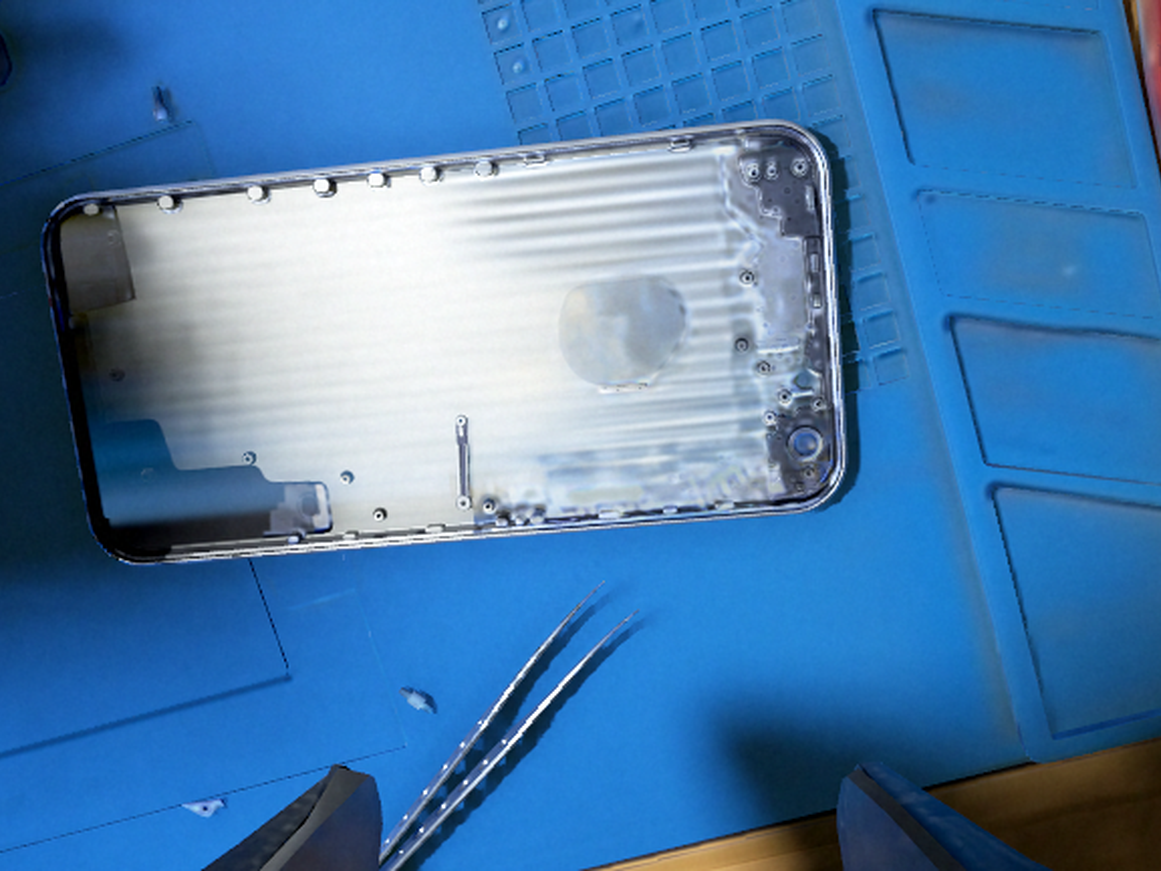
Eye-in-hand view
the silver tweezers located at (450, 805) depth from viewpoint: 23.5 centimetres
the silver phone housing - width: 7.8 centimetres
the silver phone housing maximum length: 15.9 centimetres
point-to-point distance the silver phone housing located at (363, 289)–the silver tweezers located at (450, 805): 11.0 centimetres
